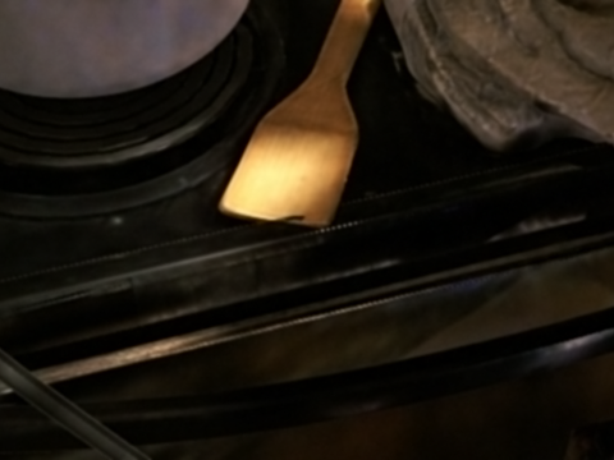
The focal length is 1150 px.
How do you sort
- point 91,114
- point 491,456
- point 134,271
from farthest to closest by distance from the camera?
point 491,456 > point 91,114 > point 134,271

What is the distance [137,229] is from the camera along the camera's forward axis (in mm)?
605

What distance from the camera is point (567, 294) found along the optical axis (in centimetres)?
67.0

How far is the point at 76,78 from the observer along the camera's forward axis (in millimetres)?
615

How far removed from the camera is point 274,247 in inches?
22.84

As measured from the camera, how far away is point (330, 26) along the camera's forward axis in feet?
2.362

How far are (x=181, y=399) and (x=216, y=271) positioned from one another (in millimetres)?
70

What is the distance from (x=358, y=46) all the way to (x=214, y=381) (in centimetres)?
21.8

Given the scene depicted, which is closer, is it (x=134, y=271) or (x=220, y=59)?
(x=134, y=271)

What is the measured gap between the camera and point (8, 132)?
644 millimetres

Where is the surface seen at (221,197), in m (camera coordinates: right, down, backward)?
(-0.046, -0.018, -0.620)

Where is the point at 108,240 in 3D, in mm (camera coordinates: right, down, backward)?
(-104, 6, -600)

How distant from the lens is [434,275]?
2.094 ft

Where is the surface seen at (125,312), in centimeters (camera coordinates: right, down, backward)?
(-9.2, 4.2, -58.1)

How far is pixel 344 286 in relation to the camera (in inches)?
25.03

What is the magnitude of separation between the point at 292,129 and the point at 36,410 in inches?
8.03

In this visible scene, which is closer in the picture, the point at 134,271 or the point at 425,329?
the point at 134,271

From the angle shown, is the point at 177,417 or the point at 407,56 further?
the point at 407,56

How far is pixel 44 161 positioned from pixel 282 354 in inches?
6.56

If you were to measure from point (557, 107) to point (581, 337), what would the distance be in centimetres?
12.4

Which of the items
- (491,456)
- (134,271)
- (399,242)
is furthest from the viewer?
(491,456)

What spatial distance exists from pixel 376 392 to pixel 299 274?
0.242 feet

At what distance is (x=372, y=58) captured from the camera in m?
0.698
